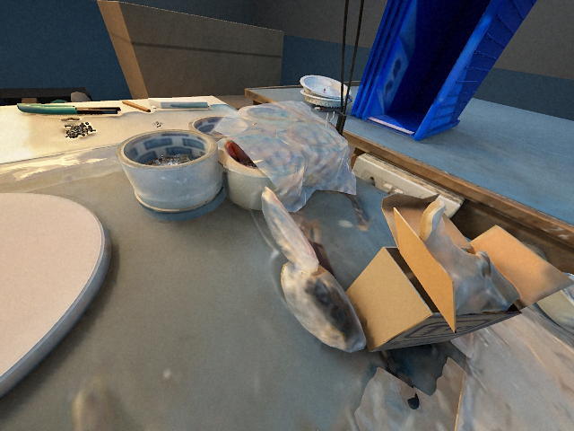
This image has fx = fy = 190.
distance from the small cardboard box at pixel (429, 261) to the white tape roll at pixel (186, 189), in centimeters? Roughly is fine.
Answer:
about 20 cm
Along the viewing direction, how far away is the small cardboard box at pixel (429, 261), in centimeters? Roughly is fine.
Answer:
about 9 cm
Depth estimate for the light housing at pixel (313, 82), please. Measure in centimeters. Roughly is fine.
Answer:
about 70 cm
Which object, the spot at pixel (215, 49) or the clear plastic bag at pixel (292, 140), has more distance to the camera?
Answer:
the spot at pixel (215, 49)
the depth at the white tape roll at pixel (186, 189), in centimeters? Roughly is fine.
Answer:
about 19 cm
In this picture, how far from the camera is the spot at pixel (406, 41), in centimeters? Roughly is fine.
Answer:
about 52 cm
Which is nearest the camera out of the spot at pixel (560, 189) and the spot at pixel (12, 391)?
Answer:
the spot at pixel (12, 391)
